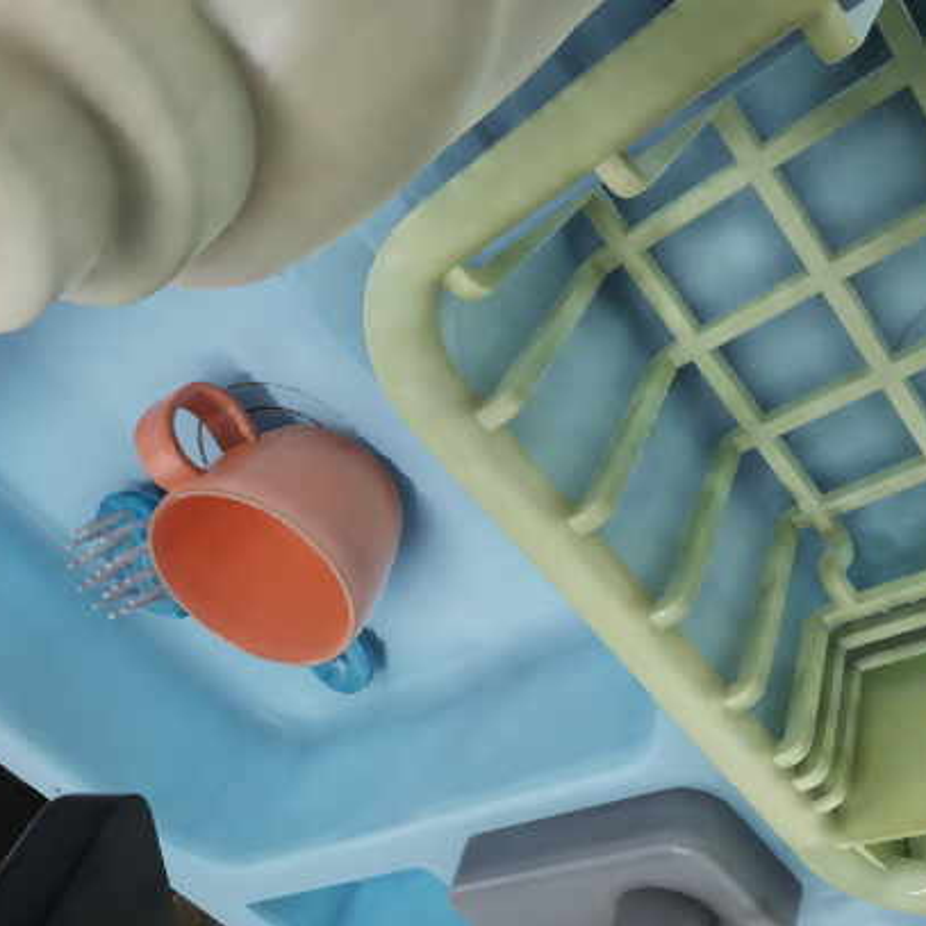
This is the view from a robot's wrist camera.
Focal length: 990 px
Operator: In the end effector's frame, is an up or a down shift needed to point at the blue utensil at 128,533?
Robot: down
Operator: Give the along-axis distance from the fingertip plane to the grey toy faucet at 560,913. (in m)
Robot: about 0.100 metres
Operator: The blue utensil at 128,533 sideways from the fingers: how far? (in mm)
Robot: 135 millimetres left
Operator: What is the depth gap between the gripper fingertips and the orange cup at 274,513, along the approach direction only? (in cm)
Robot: about 13.2 centimetres
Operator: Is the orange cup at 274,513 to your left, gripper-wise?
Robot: yes
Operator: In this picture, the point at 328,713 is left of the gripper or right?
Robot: left
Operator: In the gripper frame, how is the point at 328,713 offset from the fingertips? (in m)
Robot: 0.091 metres left; 0.144 metres down; 0.206 metres forward
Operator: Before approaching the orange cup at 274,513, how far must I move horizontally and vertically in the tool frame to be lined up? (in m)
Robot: 0.073 metres left; 0.031 metres down
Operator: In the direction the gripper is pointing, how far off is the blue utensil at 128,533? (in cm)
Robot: about 18.4 centimetres
